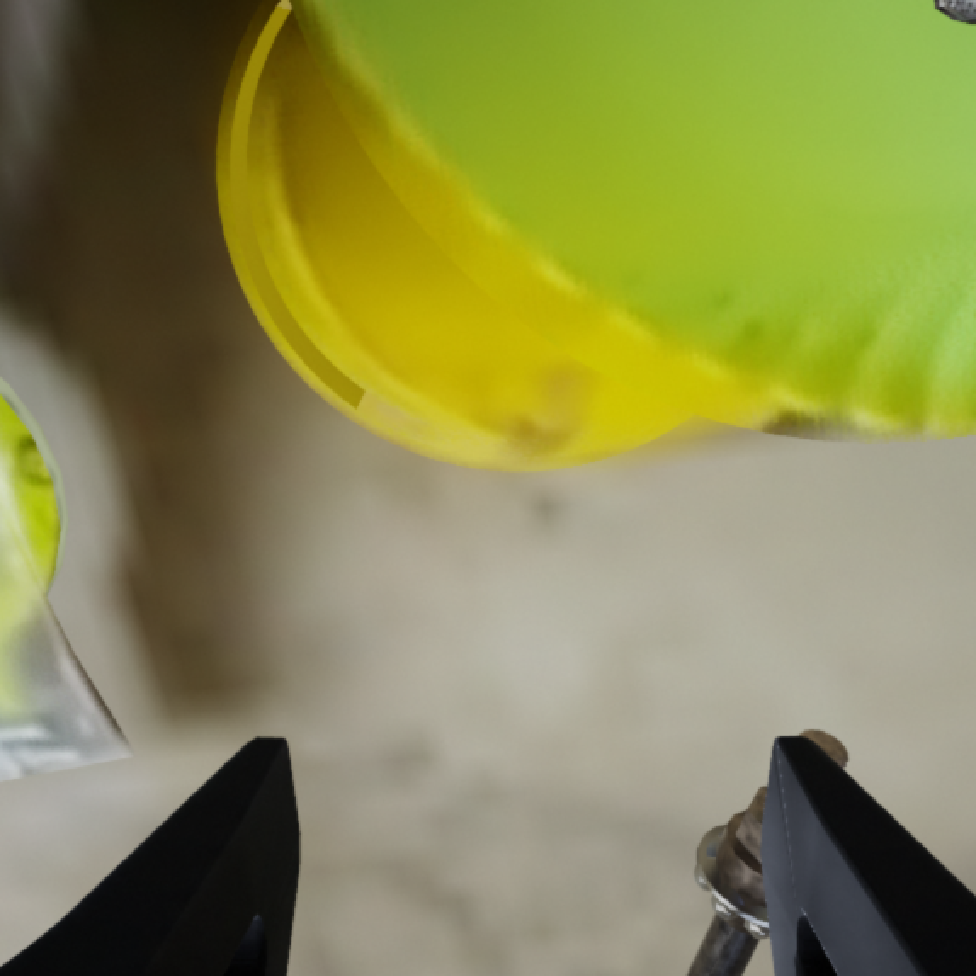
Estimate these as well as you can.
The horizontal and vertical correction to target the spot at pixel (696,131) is 2.3 cm right and 3.4 cm up.
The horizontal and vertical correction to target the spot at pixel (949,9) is 5.5 cm right and 5.0 cm up.
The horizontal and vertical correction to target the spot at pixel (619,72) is 1.2 cm right and 4.3 cm up.
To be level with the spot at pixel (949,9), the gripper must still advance 9.1 cm.
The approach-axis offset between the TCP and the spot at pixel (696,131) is 9.0 cm.
